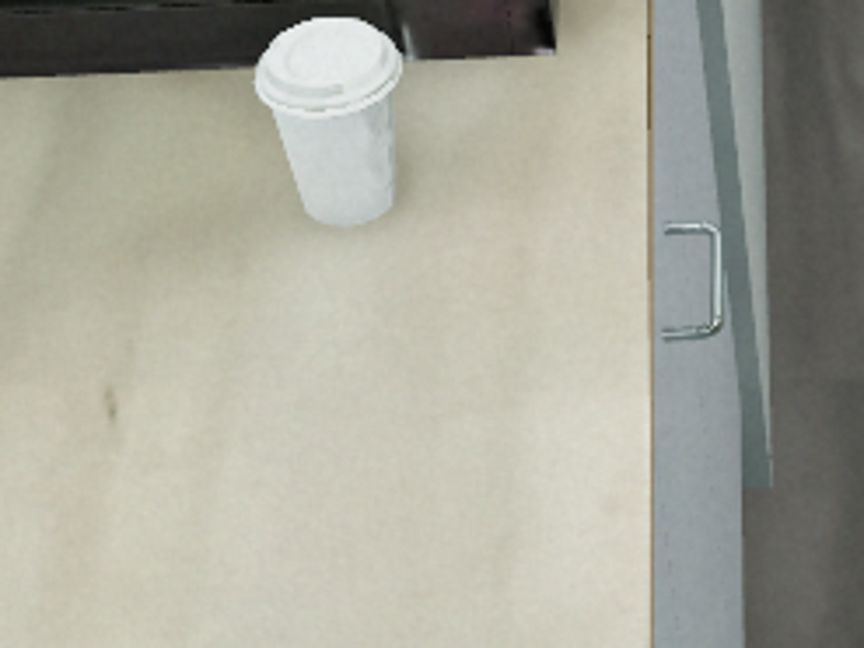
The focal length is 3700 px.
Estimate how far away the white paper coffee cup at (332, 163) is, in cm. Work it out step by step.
Physical size ≈ 5.7 cm
Opposite edges: (294, 170), (395, 153)
Size in the image = √((395 - 294)² + (170 - 153)²) = 102 px
Depth = focal length × physical size / size in the image = 3700 × 5.7 / 102 = 206.8 cm
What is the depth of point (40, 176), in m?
2.179
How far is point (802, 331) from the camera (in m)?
3.290
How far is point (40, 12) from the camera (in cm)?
223.9
